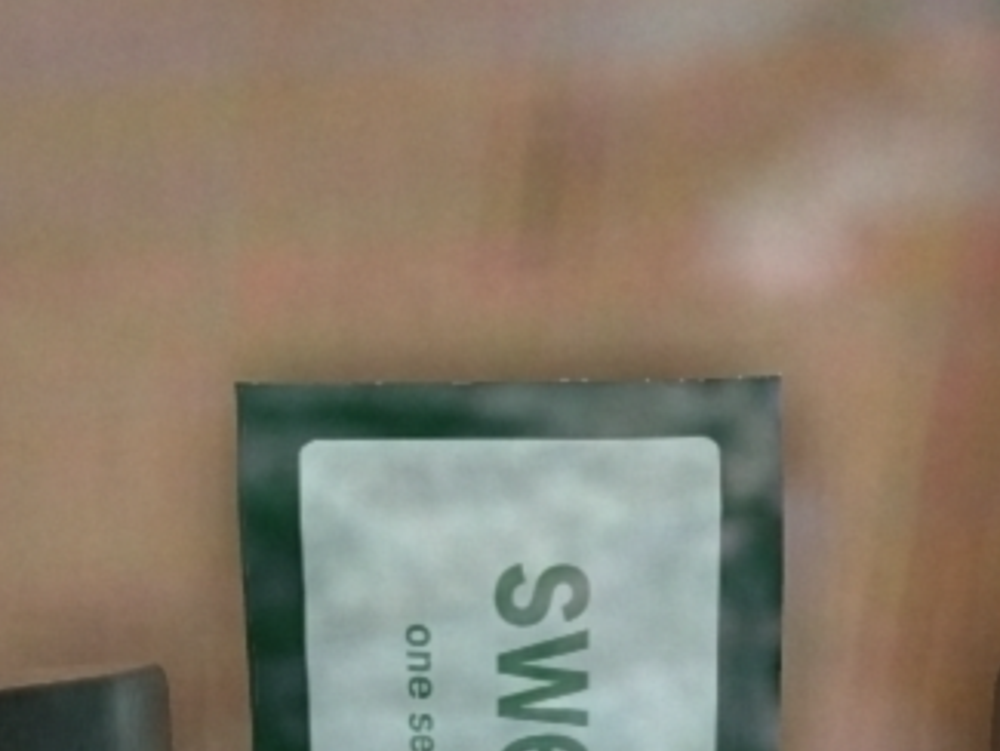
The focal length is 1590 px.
Query: Which way is point (x=530, y=257) from the hand, and how far along each of the hand's axes?
Result: left: 4 mm / up: 33 mm / forward: 5 mm
Query: Tell me how much farther the gripper must advance to line up with point (x=909, y=192).
Result: 6 mm
Query: Does the end effector need a leftward or rightward shift to align with point (x=909, y=192)?
Result: right
